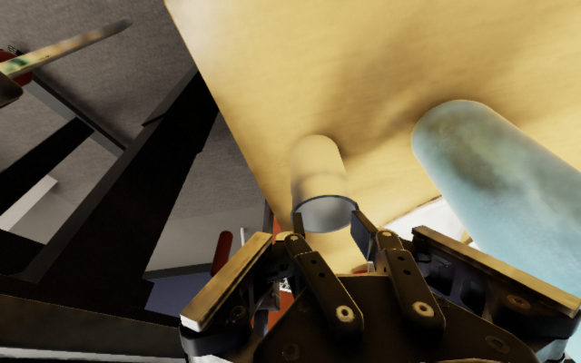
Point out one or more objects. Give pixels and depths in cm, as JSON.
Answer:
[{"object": "metallic cup", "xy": [332, 198], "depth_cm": 21.2}]

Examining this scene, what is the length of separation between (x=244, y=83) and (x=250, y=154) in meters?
0.078

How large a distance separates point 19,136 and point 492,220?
176.9 centimetres

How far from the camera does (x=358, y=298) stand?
8.0 centimetres

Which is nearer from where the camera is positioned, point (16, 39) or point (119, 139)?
point (16, 39)

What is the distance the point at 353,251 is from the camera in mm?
428

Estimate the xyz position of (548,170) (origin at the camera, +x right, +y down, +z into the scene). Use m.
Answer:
(0.151, -0.007, 0.121)

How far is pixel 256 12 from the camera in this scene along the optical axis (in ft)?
0.462

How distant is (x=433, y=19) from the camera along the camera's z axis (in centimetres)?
14.7

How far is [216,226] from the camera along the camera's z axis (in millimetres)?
1730

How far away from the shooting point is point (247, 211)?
1594mm

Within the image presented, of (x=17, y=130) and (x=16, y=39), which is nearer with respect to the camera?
(x=16, y=39)

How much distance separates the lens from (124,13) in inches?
27.96

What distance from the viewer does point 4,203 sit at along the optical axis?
643 mm

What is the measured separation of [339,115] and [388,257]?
14.4 centimetres

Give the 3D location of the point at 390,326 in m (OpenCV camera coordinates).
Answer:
(0.033, 0.048, 0.069)

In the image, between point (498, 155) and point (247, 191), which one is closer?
point (498, 155)

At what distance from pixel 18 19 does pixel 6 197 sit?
2.009 feet
